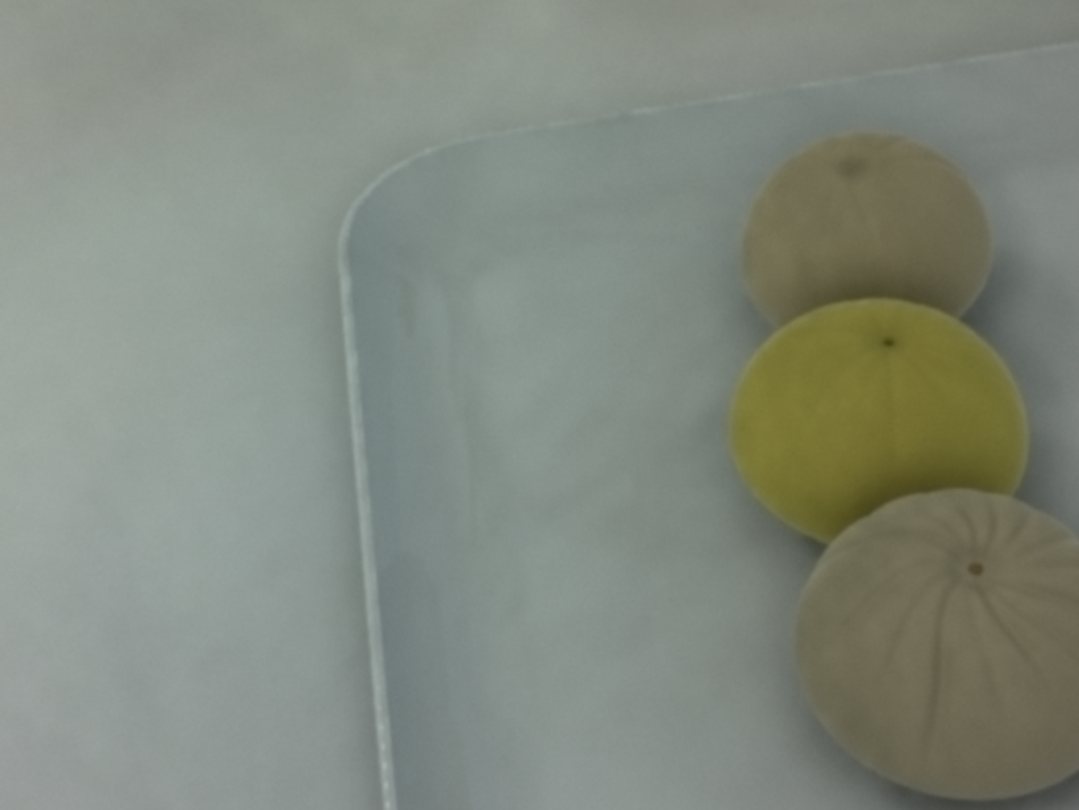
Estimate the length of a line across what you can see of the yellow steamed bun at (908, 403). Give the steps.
True size ≈ 5.2 cm
Endpoints: (731, 450), (1011, 376)
Apparent size = √((1011 - 731)² + (450 - 376)²) = 290 px
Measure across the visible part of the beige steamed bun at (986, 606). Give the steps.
True size ≈ 5.0 cm
Endpoints: (898, 783), (1035, 509)
Apparent size = √((1035 - 898)² + (783 - 509)²) = 306 px
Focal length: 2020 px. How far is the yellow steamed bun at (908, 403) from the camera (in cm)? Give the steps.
Distance from the camera = focal length × true size / apparent size = 2020 × 5.2 / 290 = 36.2 cm
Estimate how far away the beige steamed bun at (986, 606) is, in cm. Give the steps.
Distance from the camera = focal length × true size / apparent size = 2020 × 5.0 / 306 = 33.0 cm
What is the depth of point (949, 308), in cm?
39.6
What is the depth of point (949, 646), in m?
0.31
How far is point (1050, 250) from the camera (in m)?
0.43
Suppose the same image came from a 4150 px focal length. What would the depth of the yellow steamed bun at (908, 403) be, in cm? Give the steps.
Distance from the camera = focal length × true size / apparent size = 4150 × 5.2 / 290 = 74.4 cm
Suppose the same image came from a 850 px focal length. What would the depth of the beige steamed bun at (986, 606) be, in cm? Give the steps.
Distance from the camera = focal length × true size / apparent size = 850 × 5.0 / 306 = 13.9 cm
